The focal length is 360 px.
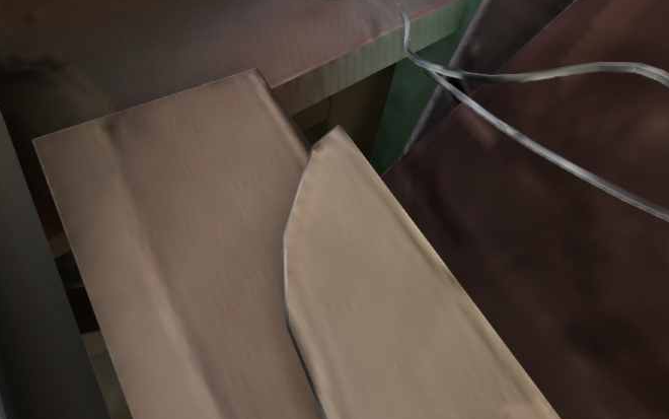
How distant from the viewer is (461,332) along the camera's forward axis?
72 millimetres

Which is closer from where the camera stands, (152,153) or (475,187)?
(152,153)

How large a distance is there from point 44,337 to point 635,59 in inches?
5.56

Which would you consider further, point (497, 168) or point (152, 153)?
point (497, 168)

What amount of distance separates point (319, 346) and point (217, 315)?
2.7 cm

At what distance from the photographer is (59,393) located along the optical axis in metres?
0.07

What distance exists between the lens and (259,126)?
0.357ft

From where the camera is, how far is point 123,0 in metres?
0.14

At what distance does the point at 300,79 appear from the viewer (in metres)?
0.13

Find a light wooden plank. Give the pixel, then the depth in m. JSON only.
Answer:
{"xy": [393, 297], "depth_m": 0.074}

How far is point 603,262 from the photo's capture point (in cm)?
10.2

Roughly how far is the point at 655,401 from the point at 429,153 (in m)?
0.11

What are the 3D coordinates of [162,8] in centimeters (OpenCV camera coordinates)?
(-6.6, -7.7, 14.1)

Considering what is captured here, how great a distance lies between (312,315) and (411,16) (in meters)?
0.13

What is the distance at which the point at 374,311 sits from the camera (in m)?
0.07

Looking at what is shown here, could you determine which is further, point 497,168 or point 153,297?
point 497,168

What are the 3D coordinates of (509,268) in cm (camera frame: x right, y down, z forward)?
(6.6, 2.2, 13.4)

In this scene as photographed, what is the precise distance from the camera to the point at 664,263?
89mm
